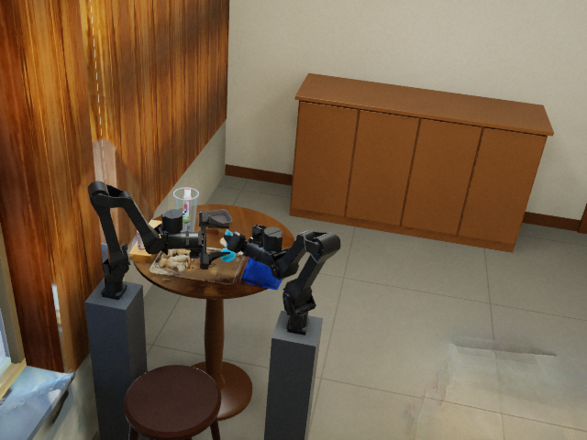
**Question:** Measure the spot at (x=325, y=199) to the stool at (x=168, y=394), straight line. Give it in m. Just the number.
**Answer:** 2.07

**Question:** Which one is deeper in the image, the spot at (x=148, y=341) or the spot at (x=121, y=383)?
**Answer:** spot at (x=148, y=341)

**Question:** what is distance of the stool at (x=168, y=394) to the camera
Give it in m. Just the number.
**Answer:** 2.19

